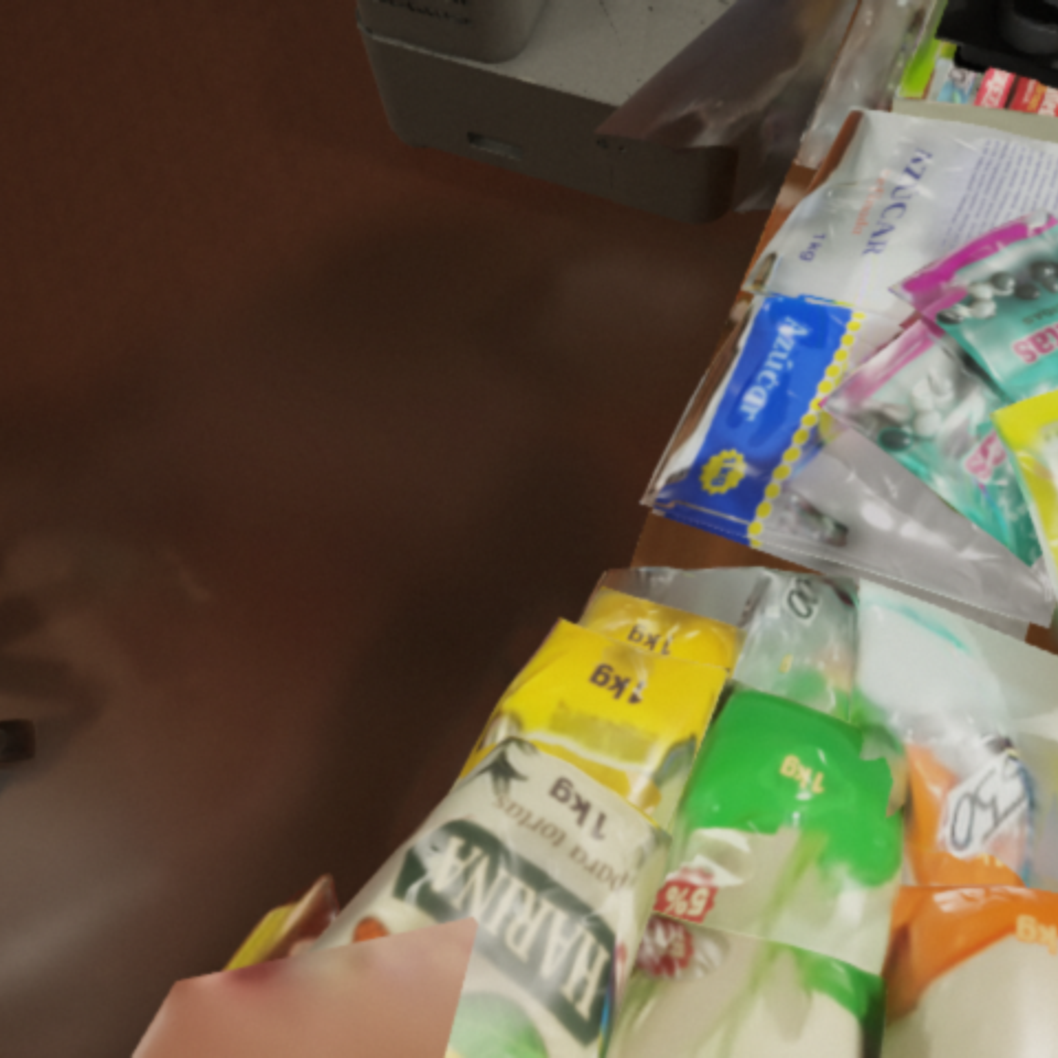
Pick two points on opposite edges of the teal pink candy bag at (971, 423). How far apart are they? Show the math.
True size: about 6.6 cm
Edges: (926, 484), (999, 387)
Apparent size = sqrt((999 - 926)^2 + (484 - 387)^2) = 121 px
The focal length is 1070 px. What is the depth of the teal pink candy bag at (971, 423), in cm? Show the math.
Distance = focal length * true size / apparent size = 1070 * 6.6 / 121 = 58.4 cm
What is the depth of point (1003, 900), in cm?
47.0
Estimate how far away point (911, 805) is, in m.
0.527
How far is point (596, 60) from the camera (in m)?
1.265
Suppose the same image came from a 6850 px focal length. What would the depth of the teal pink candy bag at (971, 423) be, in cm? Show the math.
Distance = focal length * true size / apparent size = 6850 * 6.6 / 121 = 373.6 cm
